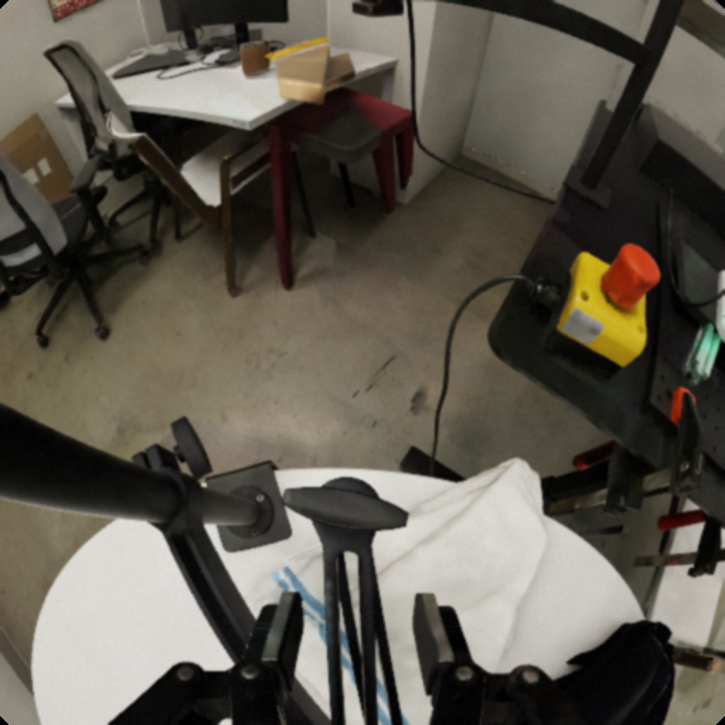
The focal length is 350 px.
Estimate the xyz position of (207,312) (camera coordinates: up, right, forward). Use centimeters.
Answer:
(19.4, -59.9, 124.9)

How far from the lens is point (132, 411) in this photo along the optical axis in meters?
1.064

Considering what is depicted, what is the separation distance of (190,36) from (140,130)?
53.1cm

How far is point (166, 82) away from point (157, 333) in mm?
998

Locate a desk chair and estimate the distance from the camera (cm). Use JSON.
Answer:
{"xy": [38, 228], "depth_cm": 75.9}

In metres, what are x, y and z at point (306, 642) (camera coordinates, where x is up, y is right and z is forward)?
(-0.256, -0.051, 0.246)

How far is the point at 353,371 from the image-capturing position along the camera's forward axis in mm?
1168

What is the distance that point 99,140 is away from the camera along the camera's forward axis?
3.124 ft

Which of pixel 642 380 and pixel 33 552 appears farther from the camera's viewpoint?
pixel 33 552

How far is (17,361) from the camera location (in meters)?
1.111

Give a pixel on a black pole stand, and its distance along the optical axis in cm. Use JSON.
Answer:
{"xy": [102, 477], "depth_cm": 9.6}

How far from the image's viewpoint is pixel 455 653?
0.079m

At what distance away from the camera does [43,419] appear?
39.85 inches

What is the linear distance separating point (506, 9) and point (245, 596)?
0.617 meters

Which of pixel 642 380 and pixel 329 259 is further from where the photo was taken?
pixel 329 259

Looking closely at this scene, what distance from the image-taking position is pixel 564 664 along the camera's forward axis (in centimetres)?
25.0

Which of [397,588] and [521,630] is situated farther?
[521,630]

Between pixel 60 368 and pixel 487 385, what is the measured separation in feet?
5.733

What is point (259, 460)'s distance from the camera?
3.364ft

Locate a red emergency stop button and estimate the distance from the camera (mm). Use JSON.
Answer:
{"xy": [640, 269], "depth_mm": 183}
